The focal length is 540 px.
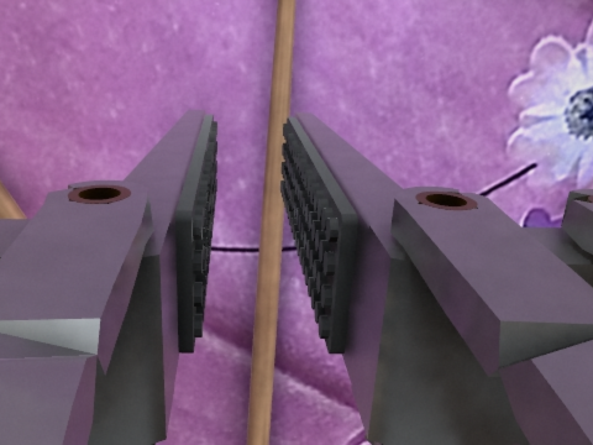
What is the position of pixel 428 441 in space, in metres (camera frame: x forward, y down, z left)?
(0.060, 0.024, -0.014)

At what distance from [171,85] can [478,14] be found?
0.303 feet

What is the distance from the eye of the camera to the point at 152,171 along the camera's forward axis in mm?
77

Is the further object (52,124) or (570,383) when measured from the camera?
(52,124)

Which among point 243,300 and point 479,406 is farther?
point 243,300

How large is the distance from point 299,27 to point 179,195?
104mm

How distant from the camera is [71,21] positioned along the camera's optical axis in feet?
0.49

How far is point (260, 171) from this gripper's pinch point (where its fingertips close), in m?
0.03

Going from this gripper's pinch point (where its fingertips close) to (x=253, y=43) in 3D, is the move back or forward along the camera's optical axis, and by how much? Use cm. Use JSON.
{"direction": "forward", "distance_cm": 2.3}

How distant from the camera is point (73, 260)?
0.04m

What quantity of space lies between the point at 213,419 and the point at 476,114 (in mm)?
135

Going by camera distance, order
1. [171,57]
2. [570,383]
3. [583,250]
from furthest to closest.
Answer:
[171,57], [583,250], [570,383]

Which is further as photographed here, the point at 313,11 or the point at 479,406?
the point at 313,11

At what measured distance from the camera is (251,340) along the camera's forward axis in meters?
0.18

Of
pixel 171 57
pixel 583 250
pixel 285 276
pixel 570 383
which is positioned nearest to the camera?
pixel 570 383

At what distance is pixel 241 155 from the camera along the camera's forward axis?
0.541ft

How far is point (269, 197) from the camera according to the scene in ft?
0.53

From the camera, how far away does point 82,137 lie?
0.16 m

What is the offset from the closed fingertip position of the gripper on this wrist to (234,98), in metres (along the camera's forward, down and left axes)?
(0.026, -0.021, 0.007)

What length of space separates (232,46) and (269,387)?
11.0 centimetres

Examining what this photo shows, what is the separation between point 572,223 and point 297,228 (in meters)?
0.06

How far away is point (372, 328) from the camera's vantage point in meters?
0.06

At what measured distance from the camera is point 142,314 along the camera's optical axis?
0.167 ft

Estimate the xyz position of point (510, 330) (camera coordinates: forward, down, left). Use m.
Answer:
(0.033, 0.006, -0.013)

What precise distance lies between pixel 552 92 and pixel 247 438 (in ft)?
0.49

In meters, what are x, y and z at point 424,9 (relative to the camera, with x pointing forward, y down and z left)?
(0.158, -0.062, -0.037)

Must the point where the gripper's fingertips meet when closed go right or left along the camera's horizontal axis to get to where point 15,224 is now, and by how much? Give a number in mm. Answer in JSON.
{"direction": "left", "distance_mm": 18}
